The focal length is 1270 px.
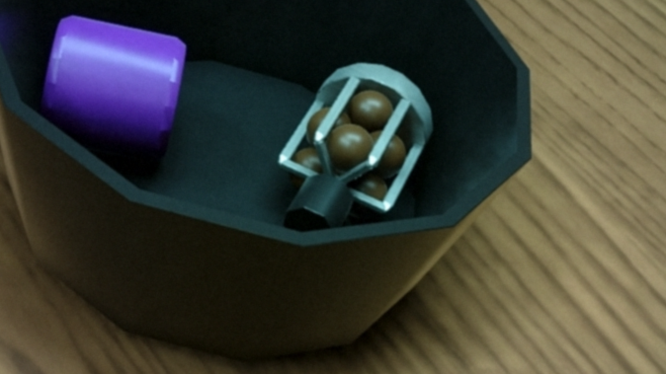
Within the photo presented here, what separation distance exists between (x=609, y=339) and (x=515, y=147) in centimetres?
6.5

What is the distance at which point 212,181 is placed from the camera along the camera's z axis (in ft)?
1.019

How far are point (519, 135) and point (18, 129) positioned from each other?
107 millimetres

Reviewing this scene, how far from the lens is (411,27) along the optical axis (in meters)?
0.327

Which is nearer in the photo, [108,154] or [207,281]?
[207,281]

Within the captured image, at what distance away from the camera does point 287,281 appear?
24.8 centimetres

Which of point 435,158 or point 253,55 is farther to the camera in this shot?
point 253,55

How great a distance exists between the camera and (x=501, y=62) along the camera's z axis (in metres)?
0.303

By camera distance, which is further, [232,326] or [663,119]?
[663,119]

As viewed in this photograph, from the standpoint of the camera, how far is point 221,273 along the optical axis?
249mm

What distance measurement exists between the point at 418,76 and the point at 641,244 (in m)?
0.078

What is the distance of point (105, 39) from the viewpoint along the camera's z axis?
29.1 cm

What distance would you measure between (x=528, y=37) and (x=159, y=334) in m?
0.185

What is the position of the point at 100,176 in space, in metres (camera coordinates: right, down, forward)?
(-0.043, -0.002, 0.236)

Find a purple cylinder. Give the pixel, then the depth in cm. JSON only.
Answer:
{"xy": [105, 75], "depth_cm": 28.8}

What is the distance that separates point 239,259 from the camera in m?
0.244

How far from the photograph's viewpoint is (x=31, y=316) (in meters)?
0.273

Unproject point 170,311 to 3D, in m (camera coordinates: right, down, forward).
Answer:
(-0.034, 0.026, 0.265)
